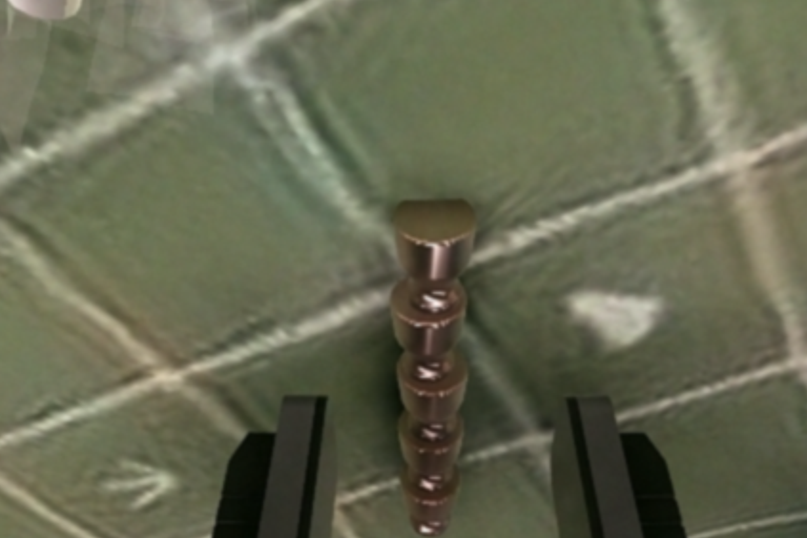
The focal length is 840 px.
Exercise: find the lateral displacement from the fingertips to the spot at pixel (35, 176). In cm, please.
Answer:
left 5.6
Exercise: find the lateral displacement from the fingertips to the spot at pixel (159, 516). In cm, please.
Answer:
left 5.9
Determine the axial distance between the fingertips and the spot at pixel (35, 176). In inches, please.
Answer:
0.7
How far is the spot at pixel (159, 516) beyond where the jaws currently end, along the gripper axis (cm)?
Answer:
1.9
